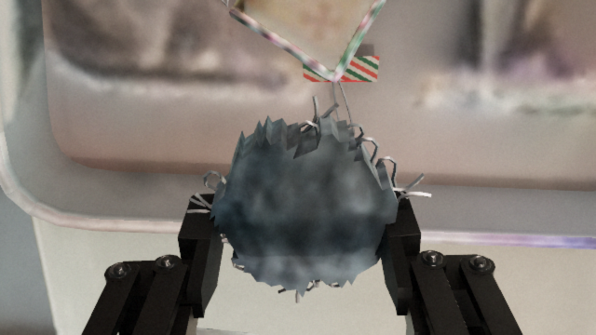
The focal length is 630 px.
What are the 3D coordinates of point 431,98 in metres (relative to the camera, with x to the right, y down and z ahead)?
(0.066, -0.034, 0.313)

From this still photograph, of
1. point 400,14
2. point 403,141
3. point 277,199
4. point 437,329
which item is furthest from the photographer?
point 403,141

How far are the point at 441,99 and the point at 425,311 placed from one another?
0.659 feet

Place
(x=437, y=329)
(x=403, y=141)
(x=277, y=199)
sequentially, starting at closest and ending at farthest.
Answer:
(x=437, y=329)
(x=277, y=199)
(x=403, y=141)

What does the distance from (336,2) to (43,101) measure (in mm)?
152

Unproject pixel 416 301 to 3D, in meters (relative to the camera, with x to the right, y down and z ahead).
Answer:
(0.025, 0.028, 0.133)

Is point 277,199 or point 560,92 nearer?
point 277,199

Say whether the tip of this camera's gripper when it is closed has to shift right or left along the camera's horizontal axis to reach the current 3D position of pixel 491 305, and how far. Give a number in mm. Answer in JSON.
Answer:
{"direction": "right", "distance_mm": 38}

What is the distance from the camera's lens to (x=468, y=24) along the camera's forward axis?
11.80 inches

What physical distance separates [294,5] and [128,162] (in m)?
0.13

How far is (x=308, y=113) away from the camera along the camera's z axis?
1.031 ft

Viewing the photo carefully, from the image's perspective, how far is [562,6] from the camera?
0.976 ft

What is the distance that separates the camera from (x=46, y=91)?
305 mm

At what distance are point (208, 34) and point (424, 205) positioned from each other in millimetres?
134

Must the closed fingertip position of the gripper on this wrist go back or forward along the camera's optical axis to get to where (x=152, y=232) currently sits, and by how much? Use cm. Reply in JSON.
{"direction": "forward", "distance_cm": 12.7}

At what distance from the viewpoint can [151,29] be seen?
298mm

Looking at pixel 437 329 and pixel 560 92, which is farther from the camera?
pixel 560 92

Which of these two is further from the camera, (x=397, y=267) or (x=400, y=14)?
(x=400, y=14)

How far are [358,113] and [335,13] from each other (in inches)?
2.79

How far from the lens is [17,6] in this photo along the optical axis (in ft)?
0.90

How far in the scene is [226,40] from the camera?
0.986ft

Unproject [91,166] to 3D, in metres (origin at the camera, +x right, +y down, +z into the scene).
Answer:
(-0.105, -0.001, 0.321)

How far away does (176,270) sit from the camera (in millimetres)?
138

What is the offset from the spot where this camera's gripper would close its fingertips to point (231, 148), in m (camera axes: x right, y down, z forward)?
(-0.034, -0.024, 0.154)

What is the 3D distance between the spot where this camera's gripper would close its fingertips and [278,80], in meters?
0.15

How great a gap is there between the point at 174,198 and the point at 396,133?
115 mm

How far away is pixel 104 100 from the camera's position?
31.0 cm
